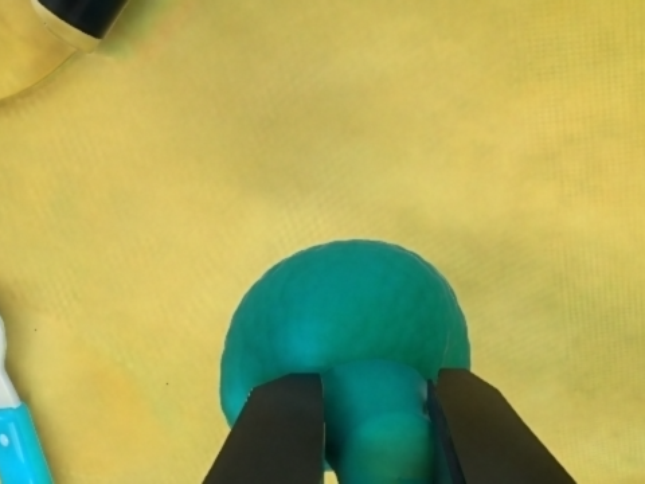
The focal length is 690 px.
Please tell me the depth of the point at (x=532, y=437) as seen from the camera. Reply in plain English. -> Roughly 9.1 cm from the viewpoint.
how far apart the point at (x=200, y=41) and the point at (x=414, y=447)
Reply in plain English. -> They're about 11.1 cm apart.
Which one is closer up, the point at (x=352, y=402) or the point at (x=200, y=41)? Reply in plain English. -> That would be the point at (x=352, y=402).
How much distance lies between the point at (x=352, y=402) and the point at (x=532, y=437), point to point? Reply in plain English. -> 2.7 cm
I want to know how far the point at (x=223, y=149) is from the camera. Reply in plain English. -> Somewhere near 17.7 cm.
Now find how far the point at (x=278, y=398) is from the point at (x=26, y=182). Reply in plain English. -> Straight line: 11.5 cm.
Work out which of the point at (x=414, y=447) and the point at (x=26, y=182) is closer to the camera. Reply in plain English. -> It's the point at (x=414, y=447).
How far away does the point at (x=278, y=398) sit from the point where this was shot? Reply in plain English. -> Close to 10.1 cm.
